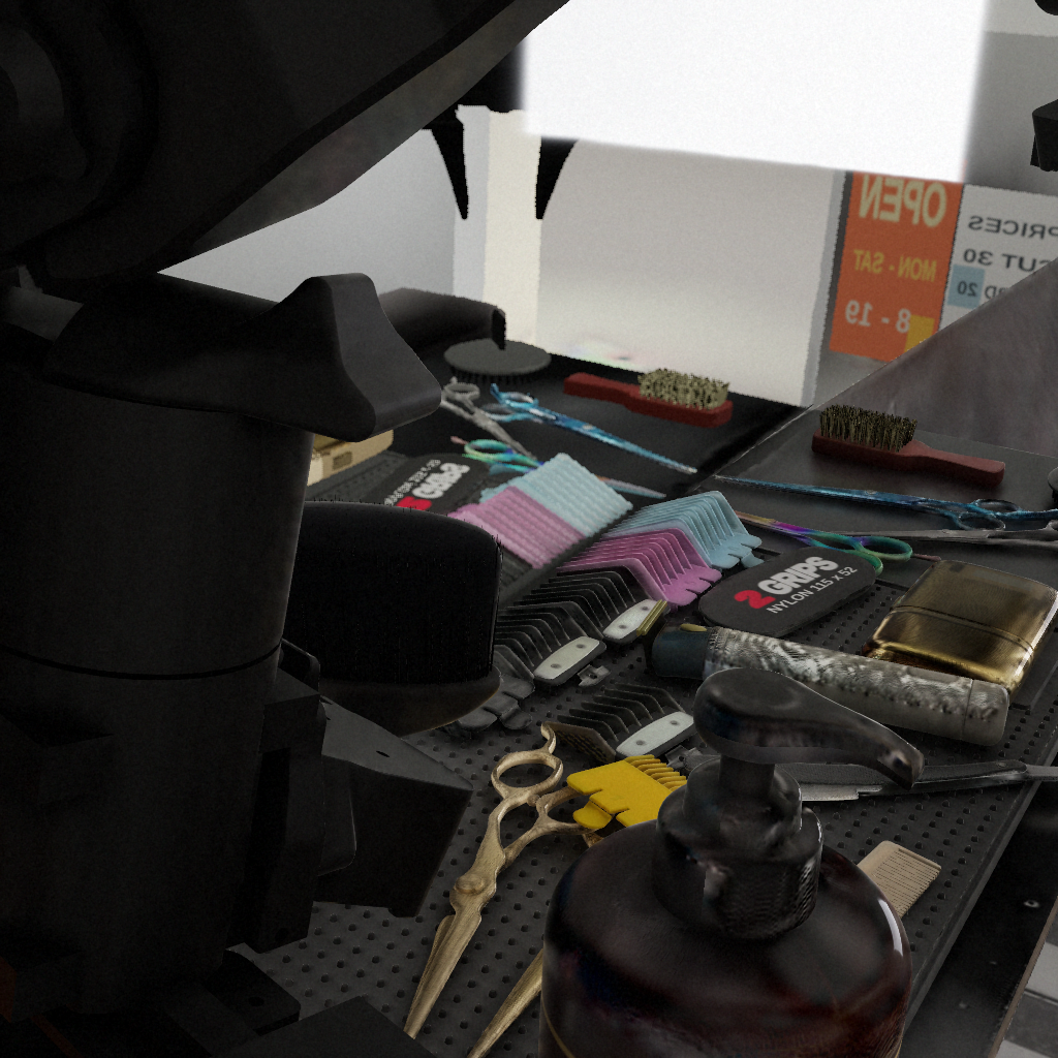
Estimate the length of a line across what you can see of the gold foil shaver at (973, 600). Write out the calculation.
Physical size: about 6.7 cm
Opposite edges: (918, 578), (1052, 632)
Apparent size = sqrt((1052 - 918)^2 + (632 - 578)^2) = 144 px
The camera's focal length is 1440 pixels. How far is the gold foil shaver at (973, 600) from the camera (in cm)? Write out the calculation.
Distance from the camera = focal length * physical size / apparent size = 1440 * 6.7 / 144 = 67.0 cm
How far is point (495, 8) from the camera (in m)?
0.188
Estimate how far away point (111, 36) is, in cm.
18.6
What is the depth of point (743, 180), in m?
0.827
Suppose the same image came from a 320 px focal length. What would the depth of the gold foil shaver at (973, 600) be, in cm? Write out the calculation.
Distance from the camera = focal length * physical size / apparent size = 320 * 6.7 / 144 = 14.9 cm
